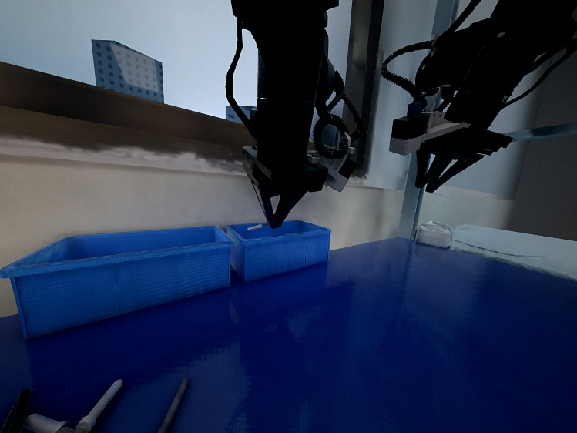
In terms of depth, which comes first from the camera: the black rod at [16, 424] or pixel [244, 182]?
The black rod at [16, 424].
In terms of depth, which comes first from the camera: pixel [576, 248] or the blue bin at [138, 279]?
The blue bin at [138, 279].
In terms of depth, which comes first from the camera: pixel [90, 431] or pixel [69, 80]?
Pixel [90, 431].
